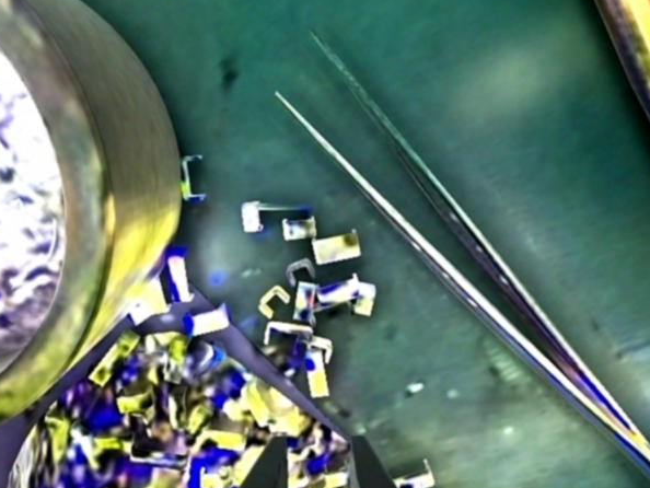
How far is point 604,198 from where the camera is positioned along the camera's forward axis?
0.124 meters

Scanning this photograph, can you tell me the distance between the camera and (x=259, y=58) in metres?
0.114

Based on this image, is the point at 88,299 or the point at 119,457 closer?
the point at 88,299

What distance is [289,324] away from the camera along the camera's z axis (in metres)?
0.130

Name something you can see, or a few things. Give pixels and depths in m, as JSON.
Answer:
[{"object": "clip", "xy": [317, 382], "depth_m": 0.130}, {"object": "silver tweezers", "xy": [633, 445], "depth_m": 0.131}]

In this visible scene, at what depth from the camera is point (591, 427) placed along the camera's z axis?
141 millimetres

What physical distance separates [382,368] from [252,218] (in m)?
0.058

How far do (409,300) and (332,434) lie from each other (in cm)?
4.6

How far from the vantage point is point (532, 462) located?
14.4cm

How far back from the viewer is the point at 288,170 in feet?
0.398

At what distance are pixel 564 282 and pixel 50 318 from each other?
0.411ft

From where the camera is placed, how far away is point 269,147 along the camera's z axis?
120 mm

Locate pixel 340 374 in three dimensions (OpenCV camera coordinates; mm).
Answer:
(5, 38, 136)

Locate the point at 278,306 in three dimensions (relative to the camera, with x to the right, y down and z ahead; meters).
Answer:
(-0.013, 0.018, 0.131)

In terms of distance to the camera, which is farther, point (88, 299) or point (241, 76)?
point (241, 76)

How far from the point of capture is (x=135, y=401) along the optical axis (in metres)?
0.124

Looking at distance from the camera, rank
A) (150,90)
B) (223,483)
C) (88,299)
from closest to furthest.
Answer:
(88,299) → (150,90) → (223,483)

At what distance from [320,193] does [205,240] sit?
34 millimetres
